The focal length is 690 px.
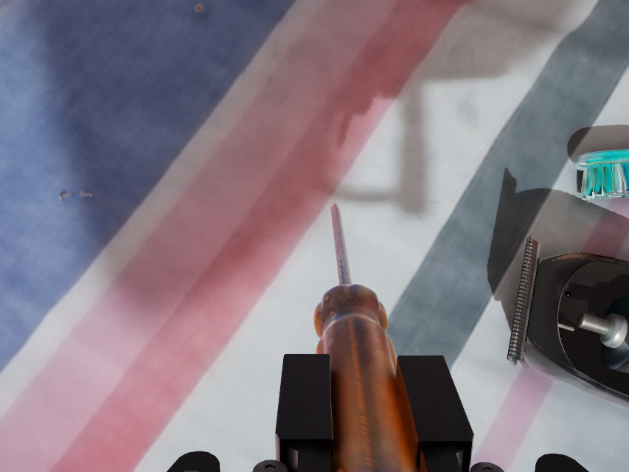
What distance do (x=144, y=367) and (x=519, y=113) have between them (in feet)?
0.540

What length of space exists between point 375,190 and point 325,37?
0.066m

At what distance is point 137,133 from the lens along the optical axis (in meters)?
0.255

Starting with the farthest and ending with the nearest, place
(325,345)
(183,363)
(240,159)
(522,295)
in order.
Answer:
(240,159)
(183,363)
(522,295)
(325,345)

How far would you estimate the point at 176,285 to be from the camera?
0.238m

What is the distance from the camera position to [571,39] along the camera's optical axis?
27.3 cm

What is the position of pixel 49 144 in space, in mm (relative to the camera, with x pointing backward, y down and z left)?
(-252, -33, 97)

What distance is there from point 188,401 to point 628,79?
7.98 inches

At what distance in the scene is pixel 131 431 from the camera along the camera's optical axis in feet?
0.731

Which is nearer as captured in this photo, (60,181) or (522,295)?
(522,295)

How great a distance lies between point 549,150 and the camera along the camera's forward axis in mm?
259

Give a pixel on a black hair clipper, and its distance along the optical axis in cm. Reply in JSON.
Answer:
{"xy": [619, 332], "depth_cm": 21.2}

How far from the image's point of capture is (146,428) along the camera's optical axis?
223 mm

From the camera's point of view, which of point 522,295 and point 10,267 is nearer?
point 522,295

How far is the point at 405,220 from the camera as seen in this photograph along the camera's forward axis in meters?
0.249

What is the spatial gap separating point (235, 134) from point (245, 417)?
102 mm

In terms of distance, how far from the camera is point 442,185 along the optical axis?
25.3 centimetres

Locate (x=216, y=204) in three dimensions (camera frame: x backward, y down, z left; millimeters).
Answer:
(-248, -11, 35)
